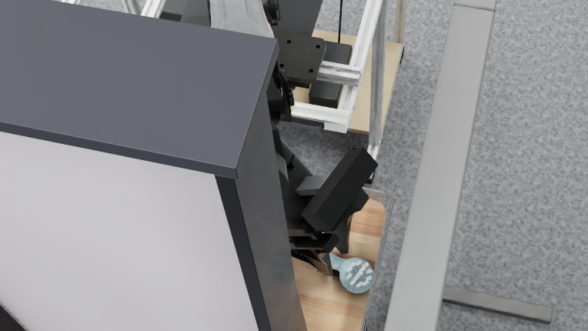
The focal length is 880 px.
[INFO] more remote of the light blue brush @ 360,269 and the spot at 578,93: The spot at 578,93
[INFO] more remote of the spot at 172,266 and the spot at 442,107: The spot at 442,107
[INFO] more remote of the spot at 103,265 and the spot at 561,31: The spot at 561,31
